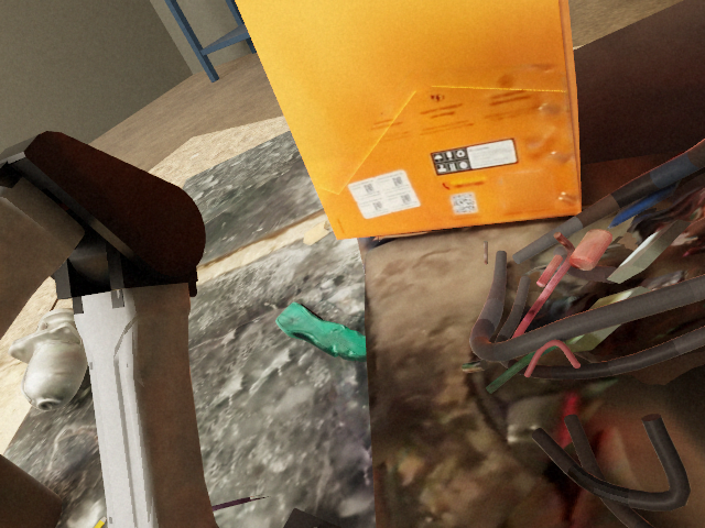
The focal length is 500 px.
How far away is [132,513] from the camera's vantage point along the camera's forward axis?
31.0 cm

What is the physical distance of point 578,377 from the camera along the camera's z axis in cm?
30.5

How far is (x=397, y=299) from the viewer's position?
19.06 inches

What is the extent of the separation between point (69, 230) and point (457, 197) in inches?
13.39

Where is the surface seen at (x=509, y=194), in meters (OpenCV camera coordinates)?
(0.148, -0.066, 0.470)

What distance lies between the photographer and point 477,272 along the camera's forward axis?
468 mm

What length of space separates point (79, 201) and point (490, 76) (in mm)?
321

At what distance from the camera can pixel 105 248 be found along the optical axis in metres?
0.31

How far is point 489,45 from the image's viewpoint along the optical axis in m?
0.40

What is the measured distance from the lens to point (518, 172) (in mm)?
454

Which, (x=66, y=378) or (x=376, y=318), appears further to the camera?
(x=66, y=378)

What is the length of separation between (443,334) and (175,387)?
0.22 meters

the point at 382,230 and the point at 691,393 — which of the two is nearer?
the point at 691,393

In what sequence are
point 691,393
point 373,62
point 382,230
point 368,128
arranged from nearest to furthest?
1. point 691,393
2. point 373,62
3. point 368,128
4. point 382,230

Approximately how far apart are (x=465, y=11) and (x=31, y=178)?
32.3cm

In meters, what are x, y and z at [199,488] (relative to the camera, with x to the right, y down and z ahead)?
(-0.104, 0.154, 0.340)

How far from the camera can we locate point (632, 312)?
0.849ft
